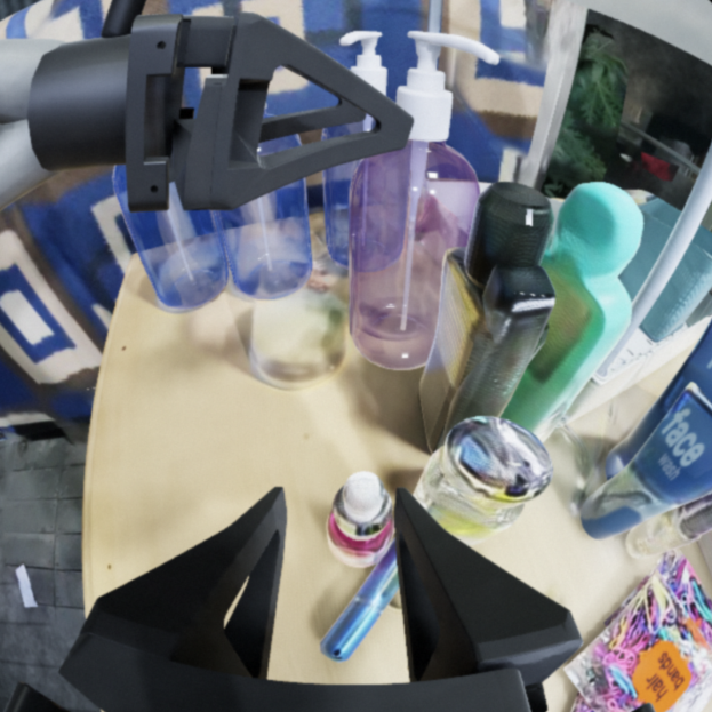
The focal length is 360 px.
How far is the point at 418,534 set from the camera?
78 mm

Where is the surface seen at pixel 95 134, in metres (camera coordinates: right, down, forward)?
(-0.090, -0.078, 0.087)

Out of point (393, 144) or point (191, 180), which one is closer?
point (191, 180)

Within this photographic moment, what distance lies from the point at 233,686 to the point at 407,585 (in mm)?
70

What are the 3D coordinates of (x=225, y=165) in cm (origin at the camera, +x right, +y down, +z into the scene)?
(-4.0, -6.0, 9.7)

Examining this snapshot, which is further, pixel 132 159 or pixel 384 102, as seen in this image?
pixel 384 102

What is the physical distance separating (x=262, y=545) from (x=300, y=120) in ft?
0.598

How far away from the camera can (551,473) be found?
4.62 inches

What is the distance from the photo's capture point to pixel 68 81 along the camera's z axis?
0.226 ft

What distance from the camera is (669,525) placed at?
13.0cm

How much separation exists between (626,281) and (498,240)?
0.244 meters

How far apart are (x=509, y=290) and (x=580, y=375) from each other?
0.068 meters

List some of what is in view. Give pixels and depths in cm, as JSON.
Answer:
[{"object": "black bottle", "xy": [470, 354], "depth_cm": 13.5}, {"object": "small pink bottle", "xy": [364, 502], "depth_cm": 10.7}]

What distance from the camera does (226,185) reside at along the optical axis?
103 millimetres

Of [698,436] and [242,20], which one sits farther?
[698,436]

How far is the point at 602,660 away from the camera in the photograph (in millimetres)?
113

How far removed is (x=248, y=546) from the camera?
7.3 cm

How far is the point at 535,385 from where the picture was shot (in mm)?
161
